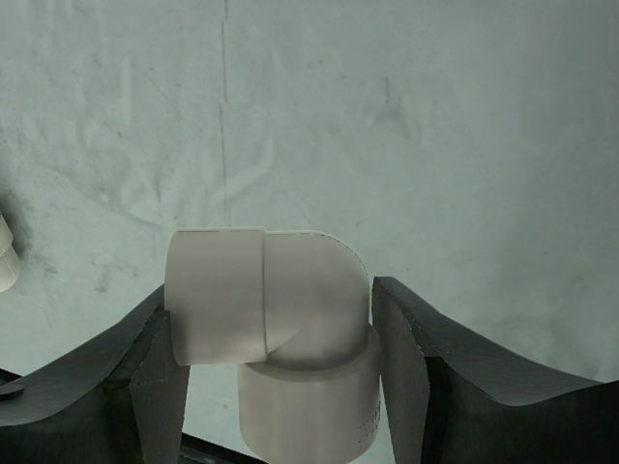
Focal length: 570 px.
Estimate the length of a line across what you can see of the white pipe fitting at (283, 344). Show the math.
Actual size: about 4.9 cm
Edges: (173, 347), (379, 343)
Apparent size = sqrt((379 - 173)^2 + (347 - 343)^2) = 206 px
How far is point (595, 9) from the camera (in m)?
0.18
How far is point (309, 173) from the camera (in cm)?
24.3
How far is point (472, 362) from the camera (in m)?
0.09
